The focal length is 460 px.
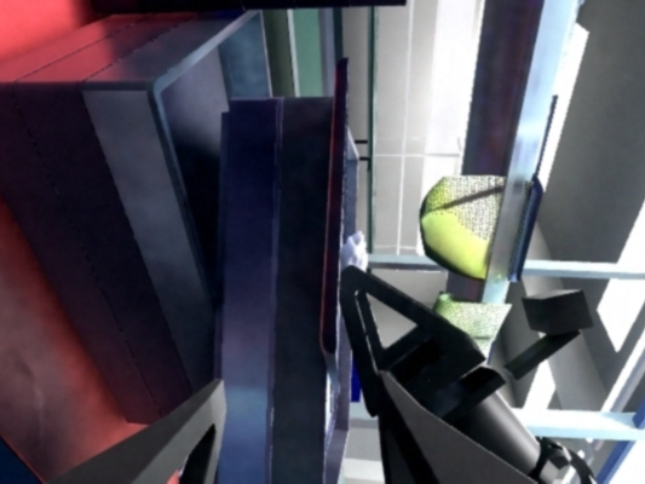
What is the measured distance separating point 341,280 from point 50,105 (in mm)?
177

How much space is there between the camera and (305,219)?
291 millimetres

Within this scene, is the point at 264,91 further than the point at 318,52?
No

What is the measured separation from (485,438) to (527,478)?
0.653 feet

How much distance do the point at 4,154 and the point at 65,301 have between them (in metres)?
0.114

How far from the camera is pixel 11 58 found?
271 mm

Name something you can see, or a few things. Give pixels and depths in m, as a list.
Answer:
- dark tray (245, 220): 0.297 m
- dark panel (340, 124): 0.223 m
- dark trays (27, 122): 0.239 m

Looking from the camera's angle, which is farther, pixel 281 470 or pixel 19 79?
pixel 281 470

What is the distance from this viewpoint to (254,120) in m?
0.295

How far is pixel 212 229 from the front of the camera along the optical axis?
408 millimetres

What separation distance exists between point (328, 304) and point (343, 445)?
333 millimetres

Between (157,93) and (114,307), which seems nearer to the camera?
(157,93)

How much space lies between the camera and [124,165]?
24.7 cm

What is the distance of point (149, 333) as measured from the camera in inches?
13.04

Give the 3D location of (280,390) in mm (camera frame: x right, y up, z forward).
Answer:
(-27, -96, 295)

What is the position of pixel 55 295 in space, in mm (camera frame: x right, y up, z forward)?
(-191, -38, 328)

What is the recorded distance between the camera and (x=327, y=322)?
18.7 centimetres

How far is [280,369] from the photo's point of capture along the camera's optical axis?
0.967 ft
